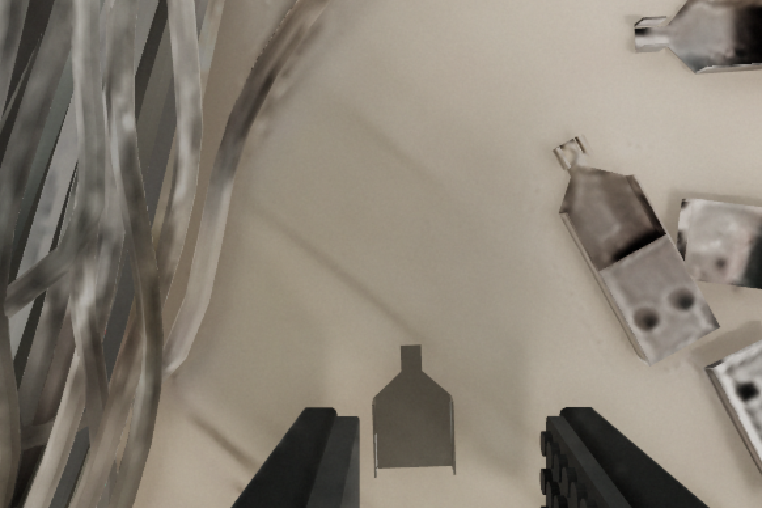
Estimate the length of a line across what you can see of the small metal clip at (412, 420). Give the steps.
Real span ≈ 1.9 cm
Opposite edges: (410, 344), (414, 467)
Apparent span = √((414 - 410)² + (467 - 344)²) = 123 px
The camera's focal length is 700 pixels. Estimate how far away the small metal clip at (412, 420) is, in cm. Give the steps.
Depth = focal length · real span / apparent span = 700 · 1.9 / 123 = 10.8 cm
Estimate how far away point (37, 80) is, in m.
0.089
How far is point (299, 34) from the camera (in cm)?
10.3
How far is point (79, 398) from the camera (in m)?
0.101
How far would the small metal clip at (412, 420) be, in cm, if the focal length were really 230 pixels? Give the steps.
Depth = focal length · real span / apparent span = 230 · 1.9 / 123 = 3.6 cm
